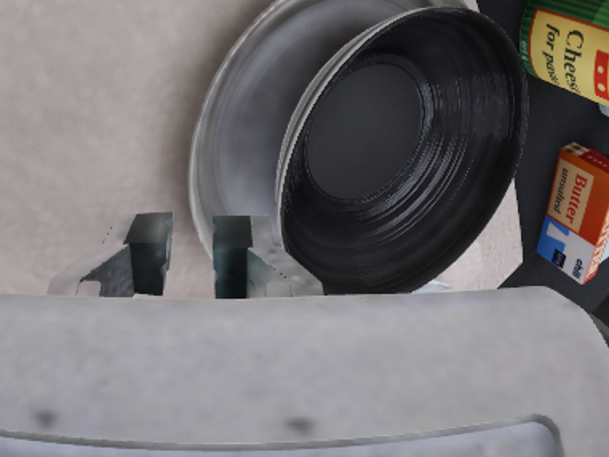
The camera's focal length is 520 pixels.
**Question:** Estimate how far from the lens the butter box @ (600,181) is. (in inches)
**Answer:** roughly 13.4in

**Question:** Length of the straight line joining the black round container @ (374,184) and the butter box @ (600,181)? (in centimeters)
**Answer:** roughly 19.6cm

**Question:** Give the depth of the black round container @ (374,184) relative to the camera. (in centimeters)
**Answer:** roughly 26.7cm

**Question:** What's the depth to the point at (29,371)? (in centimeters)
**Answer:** roughly 8.8cm

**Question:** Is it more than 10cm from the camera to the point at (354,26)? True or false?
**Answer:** true

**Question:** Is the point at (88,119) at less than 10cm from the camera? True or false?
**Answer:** false

